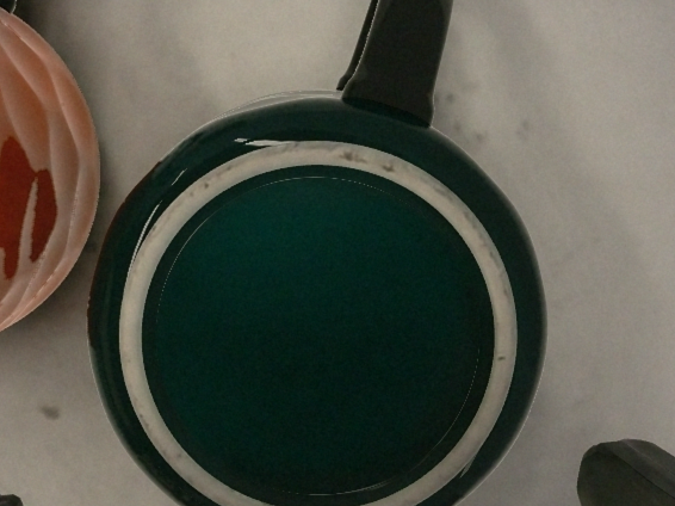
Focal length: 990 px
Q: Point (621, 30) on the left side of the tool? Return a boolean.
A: false
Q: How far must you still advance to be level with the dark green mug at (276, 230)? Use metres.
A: 0.043m more.
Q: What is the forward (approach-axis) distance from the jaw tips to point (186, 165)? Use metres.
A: Approximately 0.049m.
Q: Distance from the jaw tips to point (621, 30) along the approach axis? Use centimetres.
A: Around 13.1cm forward.
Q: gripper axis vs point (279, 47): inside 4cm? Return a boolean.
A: true
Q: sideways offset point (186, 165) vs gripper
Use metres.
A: Roughly 0.017m to the left for point (186, 165).
